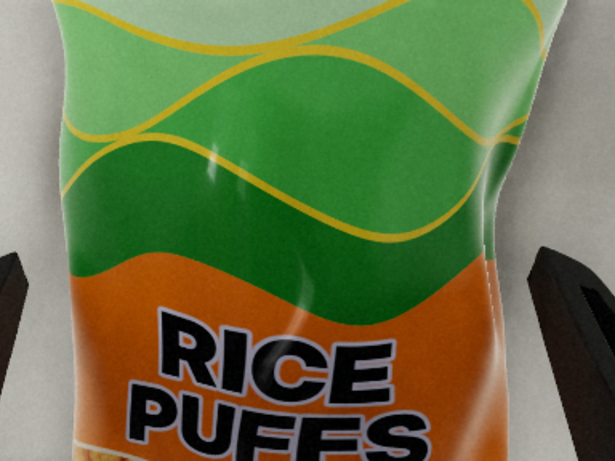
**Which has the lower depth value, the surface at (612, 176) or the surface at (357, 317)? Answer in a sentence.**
The surface at (357, 317) is the nearer one.

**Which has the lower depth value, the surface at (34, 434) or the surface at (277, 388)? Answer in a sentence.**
The surface at (277, 388) is the nearer one.

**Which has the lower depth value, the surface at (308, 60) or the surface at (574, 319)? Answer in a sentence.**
The surface at (308, 60) is the nearer one.

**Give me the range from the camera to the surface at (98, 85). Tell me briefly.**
Close to 4.2 inches.

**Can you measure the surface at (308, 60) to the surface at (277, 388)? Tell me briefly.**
About 1.9 inches apart.

